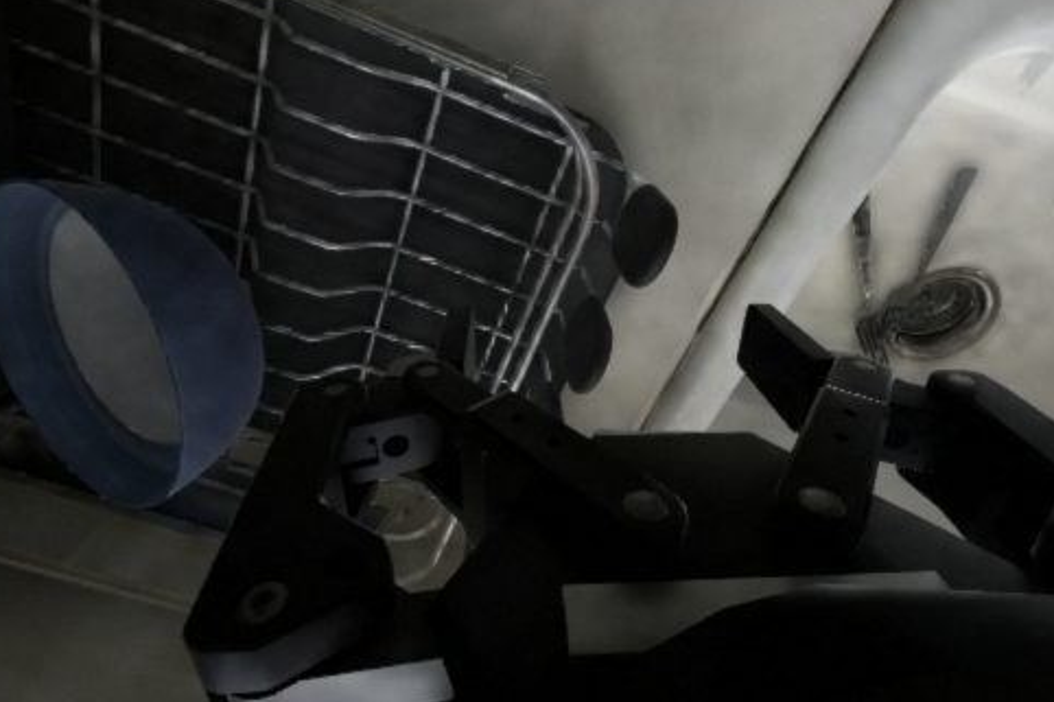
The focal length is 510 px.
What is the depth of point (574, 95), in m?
0.31
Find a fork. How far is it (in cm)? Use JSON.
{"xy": [864, 235], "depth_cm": 50.7}
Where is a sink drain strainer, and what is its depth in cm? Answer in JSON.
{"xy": [930, 309], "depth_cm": 57.2}
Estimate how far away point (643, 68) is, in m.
0.30
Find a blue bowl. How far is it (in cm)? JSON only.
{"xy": [160, 246], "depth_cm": 22.7}
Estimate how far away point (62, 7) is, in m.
0.28
